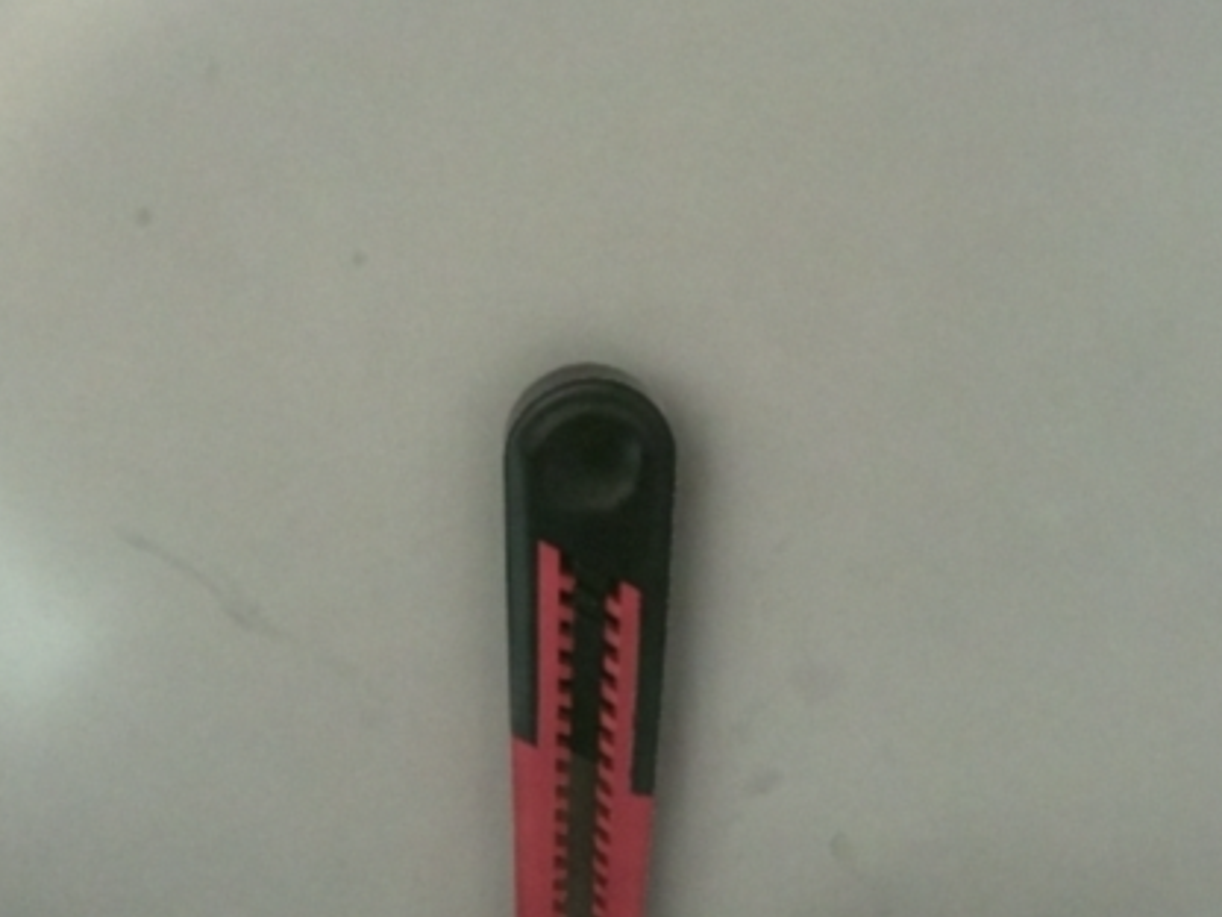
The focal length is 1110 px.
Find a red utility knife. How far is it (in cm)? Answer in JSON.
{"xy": [594, 459], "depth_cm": 15.8}
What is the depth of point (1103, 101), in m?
0.144
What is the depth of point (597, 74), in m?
0.148
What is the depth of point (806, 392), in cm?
16.5
